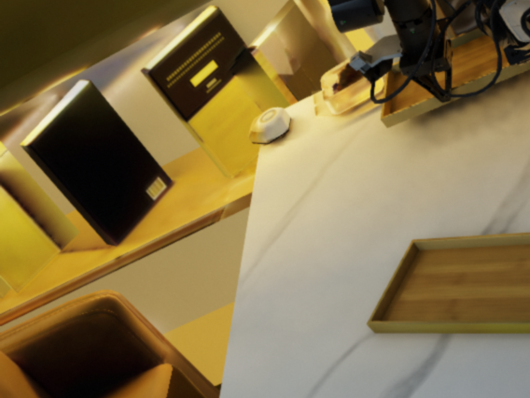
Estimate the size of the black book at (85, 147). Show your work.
Real size ≈ 26.6 cm
Edges: (52, 109), (143, 213)
Size in pixels = √((143 − 52)² + (213 − 109)²) = 138 px
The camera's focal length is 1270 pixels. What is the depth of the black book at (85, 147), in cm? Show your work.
Distance from the camera = focal length × real size ÷ size in pixels = 1270 × 26.6 ÷ 138 = 244.8 cm
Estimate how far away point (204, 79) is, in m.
2.265
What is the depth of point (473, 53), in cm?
189.5
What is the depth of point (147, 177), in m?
2.419
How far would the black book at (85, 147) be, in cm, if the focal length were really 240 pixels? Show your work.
Distance from the camera = focal length × real size ÷ size in pixels = 240 × 26.6 ÷ 138 = 46.3 cm
